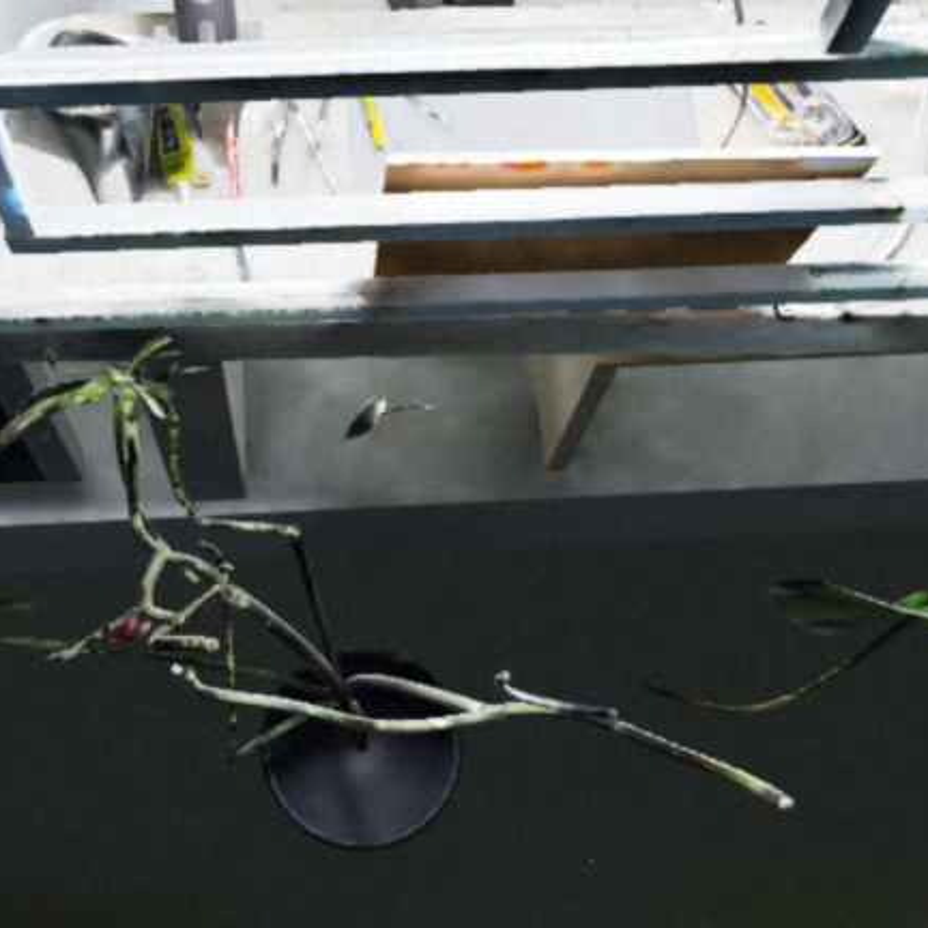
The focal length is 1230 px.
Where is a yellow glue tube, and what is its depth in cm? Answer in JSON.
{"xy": [172, 127], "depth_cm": 128.1}
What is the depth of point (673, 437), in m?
1.794
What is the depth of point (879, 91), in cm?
131.2
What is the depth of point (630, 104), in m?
1.318
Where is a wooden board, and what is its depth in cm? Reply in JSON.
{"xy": [404, 168], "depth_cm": 93.5}
